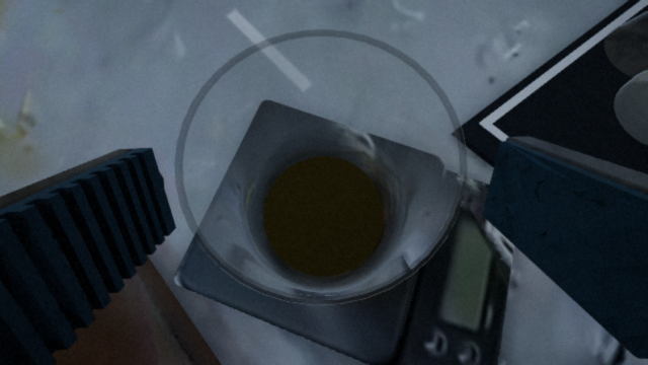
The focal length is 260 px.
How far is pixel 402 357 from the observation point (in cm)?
15.0

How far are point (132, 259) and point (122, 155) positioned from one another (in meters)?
0.02

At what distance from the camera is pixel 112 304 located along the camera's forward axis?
0.496 ft

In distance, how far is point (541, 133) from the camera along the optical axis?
0.19m

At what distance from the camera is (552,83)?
20.4 centimetres

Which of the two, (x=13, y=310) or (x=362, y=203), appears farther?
(x=362, y=203)

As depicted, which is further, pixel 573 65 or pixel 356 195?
pixel 573 65

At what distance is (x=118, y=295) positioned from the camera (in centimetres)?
15.2

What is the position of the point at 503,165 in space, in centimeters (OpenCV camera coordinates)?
(4.5, -0.4, 6.6)

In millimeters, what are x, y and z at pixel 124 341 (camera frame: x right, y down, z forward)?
(-111, 88, 146)

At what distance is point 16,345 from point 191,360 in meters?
0.13

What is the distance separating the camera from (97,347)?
0.477 feet

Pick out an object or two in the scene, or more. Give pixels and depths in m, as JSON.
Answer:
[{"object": "small glass", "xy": [330, 203], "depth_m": 0.146}]

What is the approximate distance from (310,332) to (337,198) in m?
0.07

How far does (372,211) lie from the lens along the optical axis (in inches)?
5.70

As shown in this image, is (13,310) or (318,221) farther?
(318,221)

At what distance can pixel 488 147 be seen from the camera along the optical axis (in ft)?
0.63
